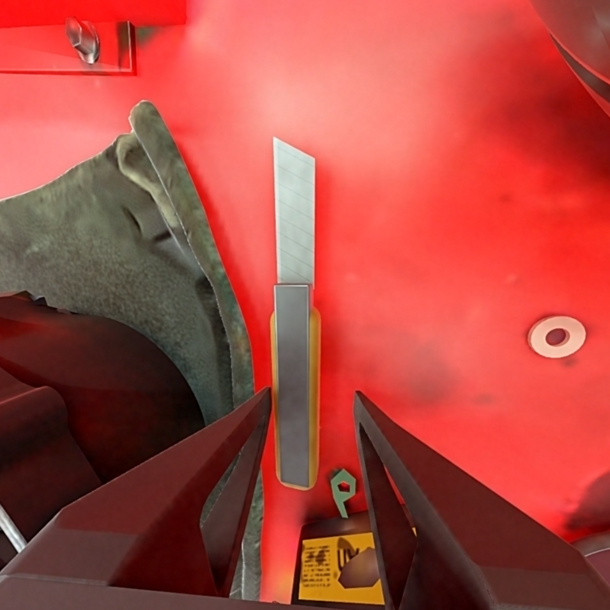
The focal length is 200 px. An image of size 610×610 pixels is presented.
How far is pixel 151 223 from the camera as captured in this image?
0.110m

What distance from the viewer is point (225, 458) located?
0.056 m

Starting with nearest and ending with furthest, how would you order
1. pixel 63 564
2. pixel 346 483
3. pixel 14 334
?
pixel 63 564
pixel 14 334
pixel 346 483

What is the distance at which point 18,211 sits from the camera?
0.127 m

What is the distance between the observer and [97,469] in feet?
0.227

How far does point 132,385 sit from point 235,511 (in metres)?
0.068

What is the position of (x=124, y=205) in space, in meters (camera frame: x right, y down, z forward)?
(-0.096, -0.054, 0.108)

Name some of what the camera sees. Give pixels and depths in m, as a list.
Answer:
- small washer (541, 329): 0.082 m
- green gasket scrap (336, 480): 0.118 m

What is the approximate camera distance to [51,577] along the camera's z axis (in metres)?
0.028

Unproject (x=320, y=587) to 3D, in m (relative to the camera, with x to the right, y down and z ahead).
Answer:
(0.009, 0.149, 0.101)

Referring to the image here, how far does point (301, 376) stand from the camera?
95mm

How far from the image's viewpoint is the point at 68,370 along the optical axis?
79mm

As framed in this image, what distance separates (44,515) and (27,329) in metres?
0.076

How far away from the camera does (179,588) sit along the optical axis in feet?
0.130

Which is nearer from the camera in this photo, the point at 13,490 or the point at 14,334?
the point at 13,490

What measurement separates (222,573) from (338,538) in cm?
9.1

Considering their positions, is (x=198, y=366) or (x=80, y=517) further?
(x=198, y=366)

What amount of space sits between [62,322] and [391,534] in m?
0.169
